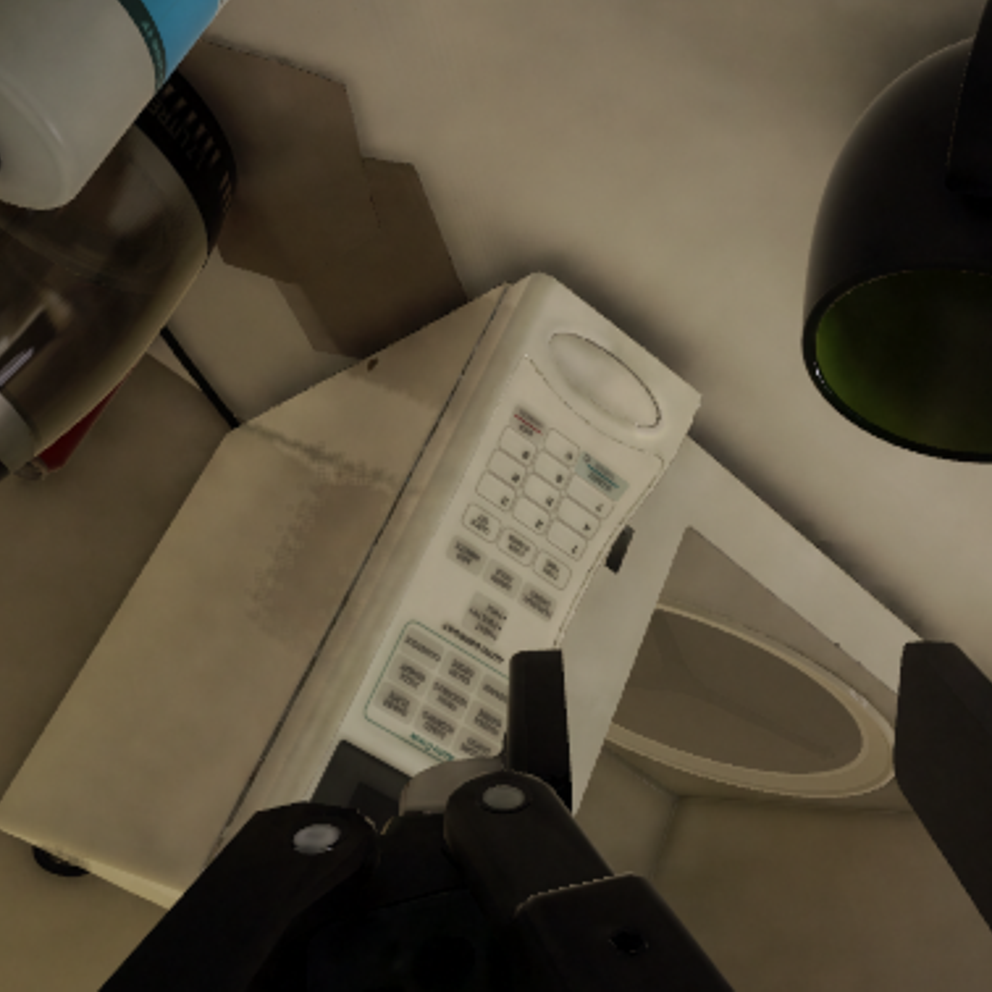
[request] pointing at the brown cardboard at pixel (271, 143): required horizontal and vertical move
Measure in mm.
[reply] Left by 141 mm, up by 89 mm.
[request] Does the end effector have to travel left to line up with the black mug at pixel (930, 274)? Reply YES or NO.
[reply] NO.
[request] I'm trying to aim at the spot at pixel (833, 53) — tell me the sideways and up/down shift. Measure in mm.
[reply] Right by 78 mm, up by 113 mm.
[request] left or right of the gripper, the spot at pixel (534, 528)?
[reply] Left.
[request] Please estimate the fingertips' distance from the spot at pixel (720, 135). Measure in mm.
[reply] Around 314 mm.
[request] Determine the axial distance between the fingertips and the black mug. Measure in mm.
[reply] Around 249 mm.
